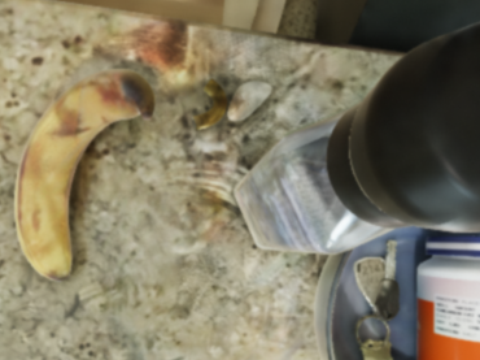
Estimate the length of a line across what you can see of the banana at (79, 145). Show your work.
Actual size ~ 13.8 cm
Endpoints: (24, 253), (120, 68)
Size in pixels = sqrt((120 - 24)**2 + (253 - 68)**2) = 208 px
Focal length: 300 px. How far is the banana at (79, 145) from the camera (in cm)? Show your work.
Depth = focal length * actual size / size in pixels = 300 * 13.8 / 208 = 19.9 cm
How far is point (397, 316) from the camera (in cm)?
22.9
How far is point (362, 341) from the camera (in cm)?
22.8
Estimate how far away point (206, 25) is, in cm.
24.5
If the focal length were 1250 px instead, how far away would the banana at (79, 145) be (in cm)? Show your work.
Depth = focal length * actual size / size in pixels = 1250 * 13.8 / 208 = 82.9 cm
